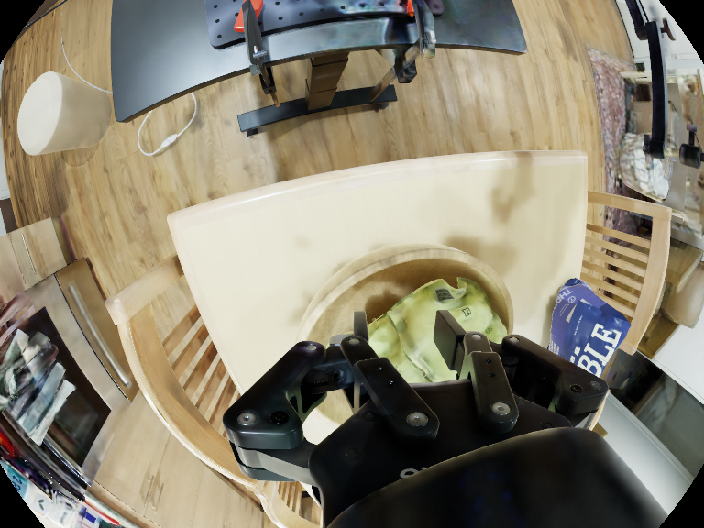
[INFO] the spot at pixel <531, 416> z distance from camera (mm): 67
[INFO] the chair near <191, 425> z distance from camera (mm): 349
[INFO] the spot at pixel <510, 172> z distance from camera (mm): 374
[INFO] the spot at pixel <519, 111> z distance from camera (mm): 1085
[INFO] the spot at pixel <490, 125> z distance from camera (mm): 1095
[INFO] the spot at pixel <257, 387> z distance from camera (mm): 84
